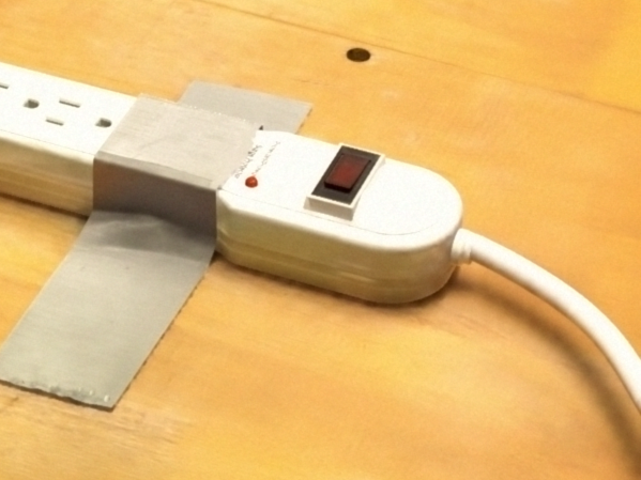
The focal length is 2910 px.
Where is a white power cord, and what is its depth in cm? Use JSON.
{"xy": [597, 331], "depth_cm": 95.3}
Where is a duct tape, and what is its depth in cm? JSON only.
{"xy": [75, 342], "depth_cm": 97.5}
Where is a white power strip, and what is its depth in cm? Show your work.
Pixel: (283, 177)
Edge pixels: (220, 184), (470, 253)
Apparent size = √((470 - 220)² + (253 - 184)²) = 259 px
Actual size ≈ 8.9 cm
Depth = focal length × actual size / apparent size = 2910 × 8.9 / 259 = 100.0 cm
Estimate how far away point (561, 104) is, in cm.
109.9
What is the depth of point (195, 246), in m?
1.015
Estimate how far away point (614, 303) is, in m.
1.003
